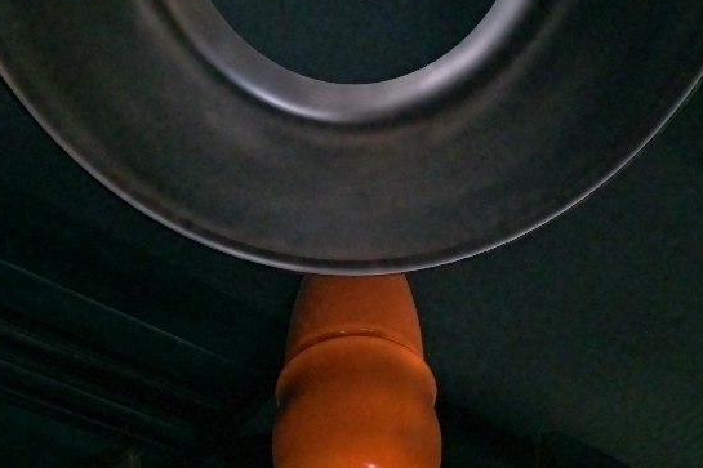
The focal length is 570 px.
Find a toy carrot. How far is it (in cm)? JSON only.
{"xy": [330, 454], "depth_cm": 11.0}
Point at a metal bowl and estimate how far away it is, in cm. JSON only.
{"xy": [472, 178], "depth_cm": 12.2}
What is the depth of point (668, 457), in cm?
23.0
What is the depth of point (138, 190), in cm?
10.2
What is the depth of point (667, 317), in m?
0.185
